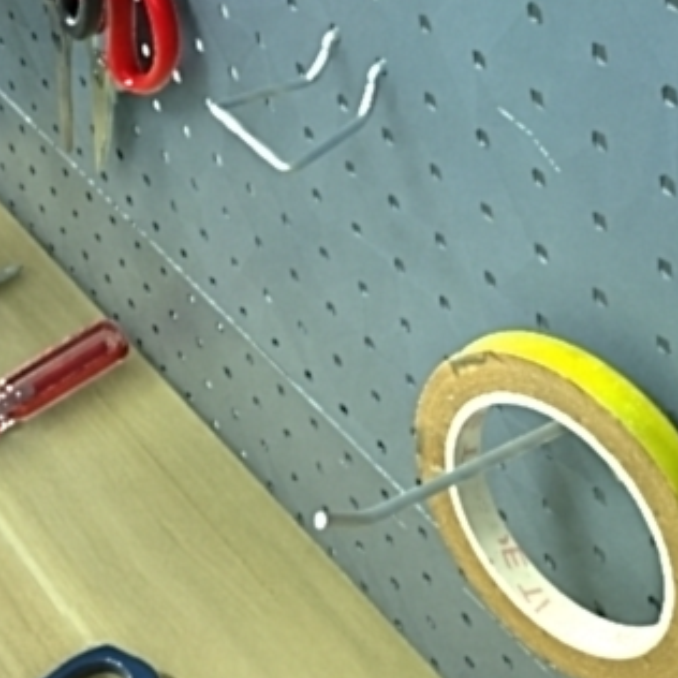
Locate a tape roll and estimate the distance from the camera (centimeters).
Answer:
(610,423), 42.9 centimeters

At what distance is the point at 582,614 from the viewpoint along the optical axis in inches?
19.46

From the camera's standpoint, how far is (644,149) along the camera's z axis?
0.401 meters

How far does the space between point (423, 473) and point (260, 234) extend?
0.549ft

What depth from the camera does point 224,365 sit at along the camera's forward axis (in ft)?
2.452

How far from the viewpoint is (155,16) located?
0.602 metres

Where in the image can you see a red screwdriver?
[46,382]

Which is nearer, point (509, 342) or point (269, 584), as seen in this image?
point (509, 342)

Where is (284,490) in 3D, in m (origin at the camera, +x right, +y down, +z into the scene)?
(-0.024, 0.066, 0.749)

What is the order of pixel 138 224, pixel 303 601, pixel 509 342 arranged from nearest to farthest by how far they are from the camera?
pixel 509 342 < pixel 303 601 < pixel 138 224

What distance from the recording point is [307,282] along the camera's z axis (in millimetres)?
622

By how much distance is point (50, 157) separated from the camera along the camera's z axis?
0.843m

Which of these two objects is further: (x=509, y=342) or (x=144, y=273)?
(x=144, y=273)

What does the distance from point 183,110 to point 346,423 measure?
0.444ft

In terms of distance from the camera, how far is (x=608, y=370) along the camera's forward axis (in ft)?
1.431

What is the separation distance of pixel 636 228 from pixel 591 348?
0.054 metres

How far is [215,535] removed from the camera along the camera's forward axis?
2.462 ft

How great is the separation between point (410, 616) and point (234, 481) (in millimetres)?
129

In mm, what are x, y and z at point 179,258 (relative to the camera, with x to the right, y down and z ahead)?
(-68, -35, 738)
